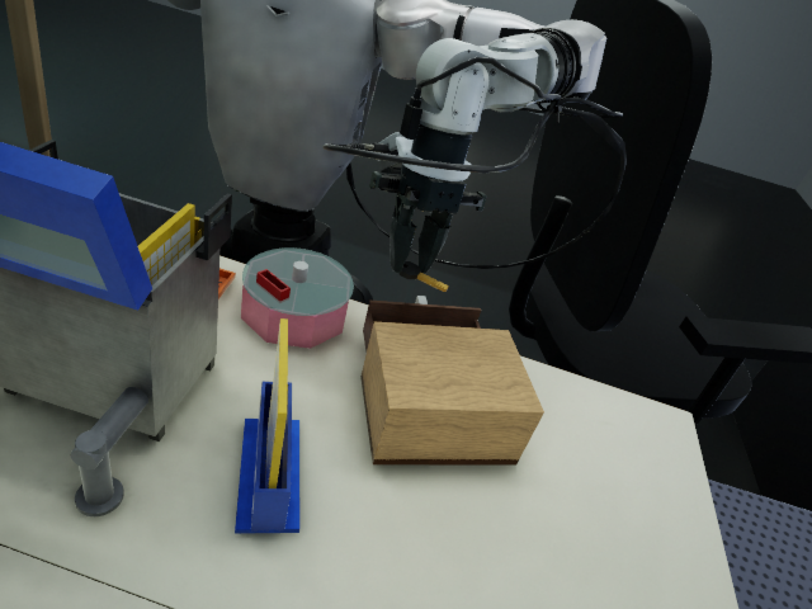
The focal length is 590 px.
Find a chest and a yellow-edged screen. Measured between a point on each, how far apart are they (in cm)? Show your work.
Chest: at (472, 414), depth ~ 51.7 cm
Yellow-edged screen: at (279, 391), depth ~ 40.3 cm
Difference across the image ~ 14.9 cm
Depth difference = 51.7 - 40.3 = 11.4 cm
Distance = sqrt(difference across the image**2 + depth difference**2) = sqrt(14.9**2 + 11.4**2) = 18.8 cm
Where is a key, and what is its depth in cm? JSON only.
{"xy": [412, 270], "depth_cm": 57.3}
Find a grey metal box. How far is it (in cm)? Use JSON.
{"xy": [84, 303], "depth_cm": 42.3}
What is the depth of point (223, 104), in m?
0.727
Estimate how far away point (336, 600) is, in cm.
43.9
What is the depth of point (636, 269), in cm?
94.5
